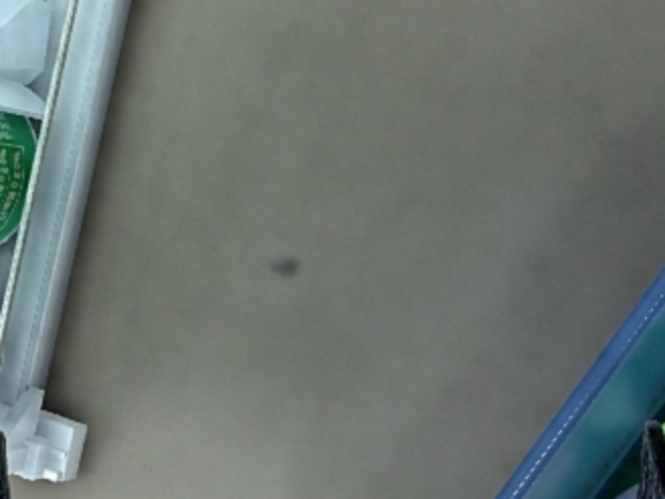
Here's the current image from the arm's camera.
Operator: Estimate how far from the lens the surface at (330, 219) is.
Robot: ~0.34 meters
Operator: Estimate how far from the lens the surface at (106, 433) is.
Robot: ~0.36 meters
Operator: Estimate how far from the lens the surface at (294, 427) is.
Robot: ~0.34 meters
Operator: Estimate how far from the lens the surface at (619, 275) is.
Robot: ~0.31 meters
